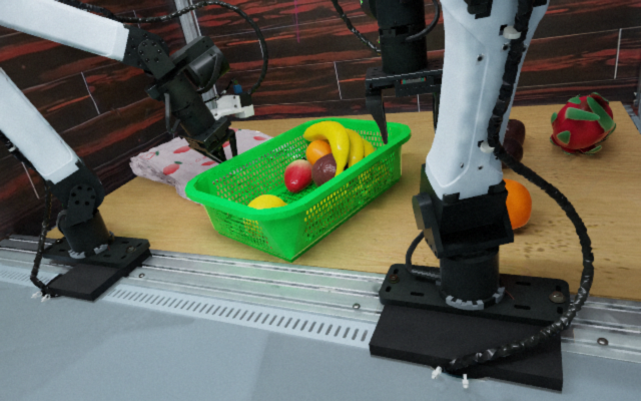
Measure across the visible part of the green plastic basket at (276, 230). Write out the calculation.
True span ~ 36.5 cm
Edges: (218, 231), (410, 137)
Span in pixels = sqrt((410 - 218)**2 + (231 - 137)**2) = 214 px
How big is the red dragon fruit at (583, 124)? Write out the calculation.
True span ~ 9.3 cm
Edges: (561, 108), (604, 140)
Span in pixels = sqrt((604 - 561)**2 + (140 - 108)**2) = 54 px
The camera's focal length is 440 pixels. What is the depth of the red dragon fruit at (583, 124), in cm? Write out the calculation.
Distance = focal length * true span / span in pixels = 440 * 9.3 / 54 = 75.8 cm
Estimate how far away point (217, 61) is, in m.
0.73
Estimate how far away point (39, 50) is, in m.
0.96
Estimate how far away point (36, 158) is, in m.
0.65
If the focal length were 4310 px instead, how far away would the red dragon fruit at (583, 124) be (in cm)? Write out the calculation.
Distance = focal length * true span / span in pixels = 4310 * 9.3 / 54 = 742.3 cm
